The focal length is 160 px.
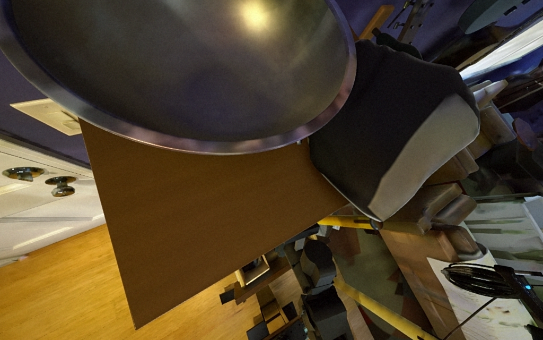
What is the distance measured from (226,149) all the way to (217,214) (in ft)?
0.268

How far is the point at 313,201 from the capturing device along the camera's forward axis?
15.9 cm

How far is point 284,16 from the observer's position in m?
0.158

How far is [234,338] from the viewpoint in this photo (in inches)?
50.14

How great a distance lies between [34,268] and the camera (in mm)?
1120

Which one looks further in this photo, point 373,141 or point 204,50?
point 204,50

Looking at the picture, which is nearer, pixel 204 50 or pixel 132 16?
pixel 132 16

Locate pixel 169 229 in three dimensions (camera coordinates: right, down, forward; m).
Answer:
(-0.079, 0.046, 0.123)

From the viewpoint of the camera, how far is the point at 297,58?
0.539 ft

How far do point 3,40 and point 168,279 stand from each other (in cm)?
14.3

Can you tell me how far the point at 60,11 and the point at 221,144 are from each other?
13.0cm

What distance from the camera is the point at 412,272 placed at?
1485 millimetres

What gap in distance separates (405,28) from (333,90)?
1.876ft

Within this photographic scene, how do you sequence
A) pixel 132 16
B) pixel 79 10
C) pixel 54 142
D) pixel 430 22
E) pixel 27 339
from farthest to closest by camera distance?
pixel 27 339
pixel 430 22
pixel 54 142
pixel 132 16
pixel 79 10

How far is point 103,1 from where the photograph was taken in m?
0.113

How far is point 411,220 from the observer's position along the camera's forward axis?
4.233 ft

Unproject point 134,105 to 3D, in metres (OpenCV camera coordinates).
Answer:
(-0.102, -0.047, 0.117)

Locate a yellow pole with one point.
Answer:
[398,320]
